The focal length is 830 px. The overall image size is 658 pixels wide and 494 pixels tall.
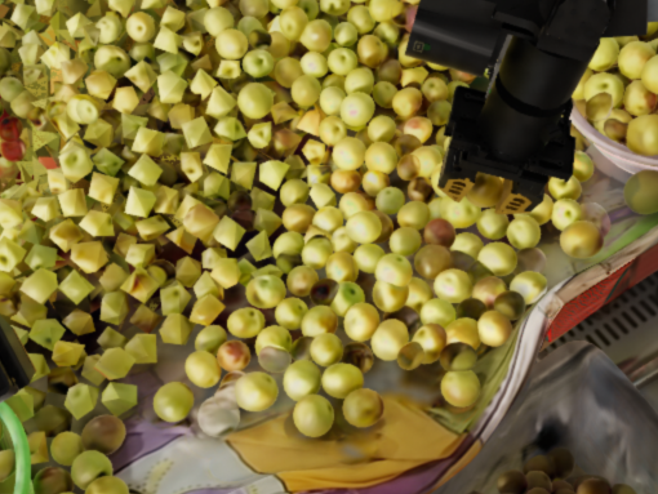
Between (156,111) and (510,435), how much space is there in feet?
1.907

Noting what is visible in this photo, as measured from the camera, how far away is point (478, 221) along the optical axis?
91.7cm

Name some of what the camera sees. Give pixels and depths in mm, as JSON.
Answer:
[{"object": "plum", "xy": [489, 288], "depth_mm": 849}]

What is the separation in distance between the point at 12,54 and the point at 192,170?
404 mm

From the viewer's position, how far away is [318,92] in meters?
1.035

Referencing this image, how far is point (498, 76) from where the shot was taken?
0.621 metres

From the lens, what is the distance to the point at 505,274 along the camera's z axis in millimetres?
869

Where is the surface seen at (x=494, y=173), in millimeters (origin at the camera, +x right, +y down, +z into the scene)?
(130, -58, 652)

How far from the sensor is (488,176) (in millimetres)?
708

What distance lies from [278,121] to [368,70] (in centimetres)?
13.3

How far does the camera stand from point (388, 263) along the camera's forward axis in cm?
84.5

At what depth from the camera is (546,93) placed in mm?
583

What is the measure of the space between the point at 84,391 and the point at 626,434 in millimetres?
607

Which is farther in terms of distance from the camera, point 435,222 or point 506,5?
point 435,222

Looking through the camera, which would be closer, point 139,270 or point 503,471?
point 139,270

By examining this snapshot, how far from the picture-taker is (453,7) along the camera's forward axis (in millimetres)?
558

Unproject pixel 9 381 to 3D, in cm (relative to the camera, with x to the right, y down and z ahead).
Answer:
(-19.1, 8.0, 49.3)

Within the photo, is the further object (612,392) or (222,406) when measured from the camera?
(612,392)
